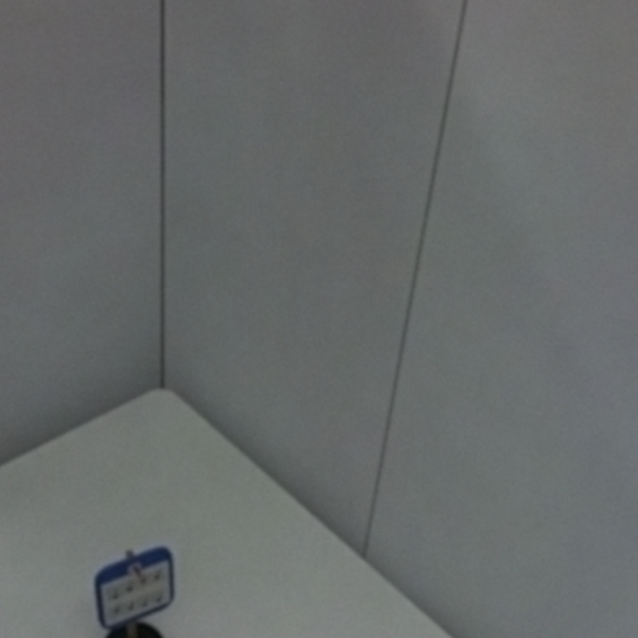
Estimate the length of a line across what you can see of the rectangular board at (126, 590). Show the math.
Physical size ≈ 8.9 cm
Opposite edges: (96, 602), (174, 573)
Size in the image = √((174 - 96)² + (602 - 573)²) = 83 px
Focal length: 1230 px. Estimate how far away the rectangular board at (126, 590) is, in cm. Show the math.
Distance from the camera = focal length · physical size / size in the image = 1230 · 8.9 / 83 = 131.9 cm
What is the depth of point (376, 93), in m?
1.136
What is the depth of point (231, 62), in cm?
128.7
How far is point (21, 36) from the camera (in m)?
1.256
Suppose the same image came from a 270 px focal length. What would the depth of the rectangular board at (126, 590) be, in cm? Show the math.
Distance from the camera = focal length · physical size / size in the image = 270 · 8.9 / 83 = 29.0 cm
